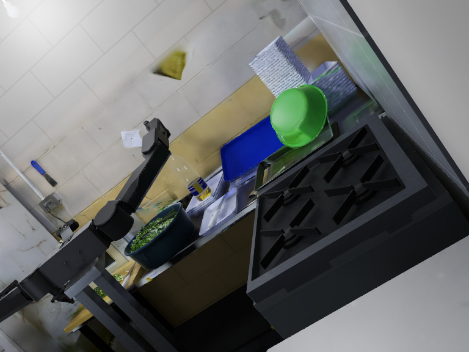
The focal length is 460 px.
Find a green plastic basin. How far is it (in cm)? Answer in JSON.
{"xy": [300, 120], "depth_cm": 212.1}
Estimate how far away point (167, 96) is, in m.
2.620
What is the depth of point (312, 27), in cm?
243.1
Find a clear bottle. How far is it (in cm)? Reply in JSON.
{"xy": [190, 176], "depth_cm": 251.5}
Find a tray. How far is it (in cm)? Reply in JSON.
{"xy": [306, 152], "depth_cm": 212.0}
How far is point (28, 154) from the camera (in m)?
2.805
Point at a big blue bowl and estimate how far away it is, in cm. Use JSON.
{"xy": [169, 249], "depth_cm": 220.8}
